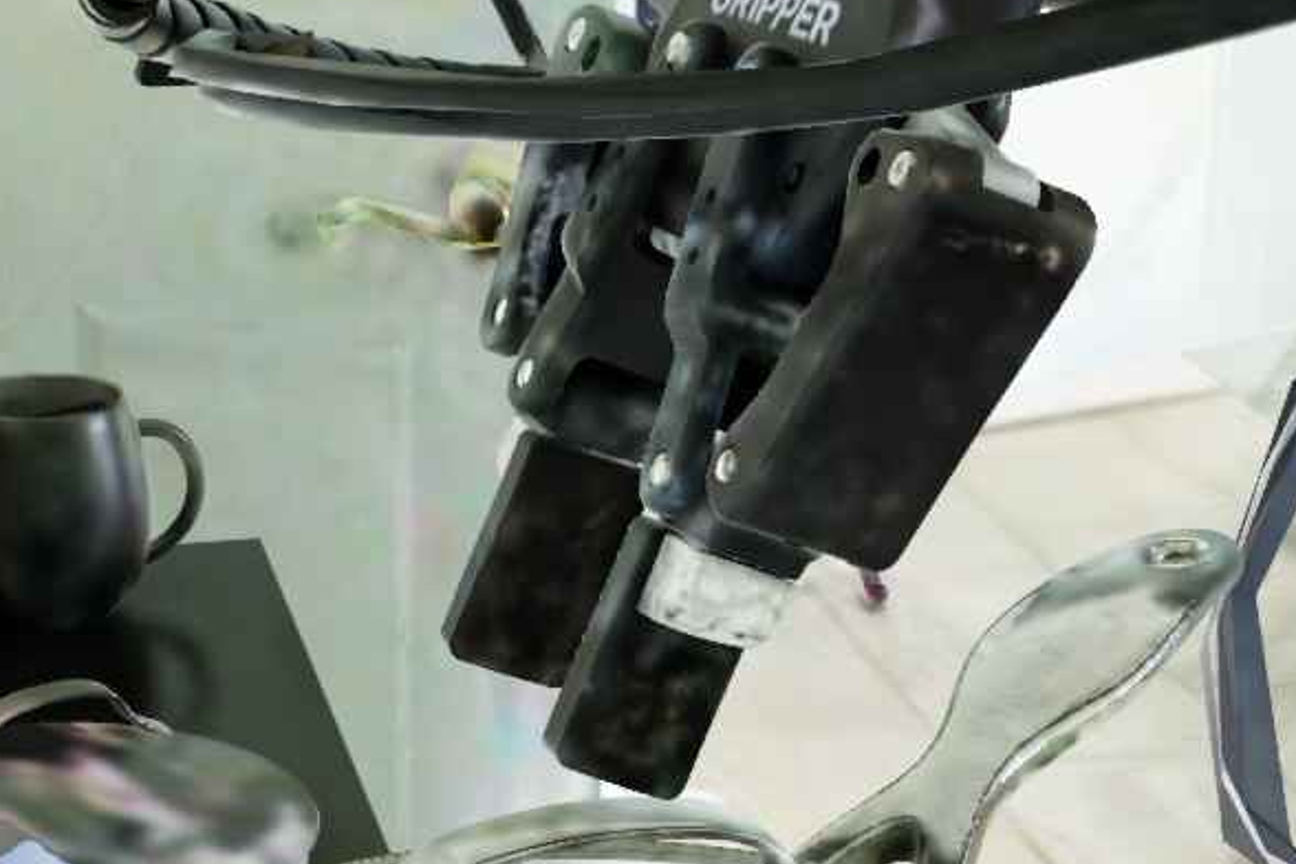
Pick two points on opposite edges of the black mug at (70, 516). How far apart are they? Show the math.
Physical size ≈ 12.7 cm
Endpoints: (70, 374), (70, 628)
Size in pixels = 628 - 374 = 254 px
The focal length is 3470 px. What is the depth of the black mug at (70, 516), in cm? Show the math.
Distance from the camera = focal length × physical size / size in pixels = 3470 × 12.7 / 254 = 173.5 cm
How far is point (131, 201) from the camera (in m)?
1.916
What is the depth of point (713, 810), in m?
0.537
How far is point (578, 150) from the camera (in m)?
0.554
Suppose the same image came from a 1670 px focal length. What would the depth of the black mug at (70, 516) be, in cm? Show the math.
Distance from the camera = focal length × physical size / size in pixels = 1670 × 12.7 / 254 = 83.5 cm
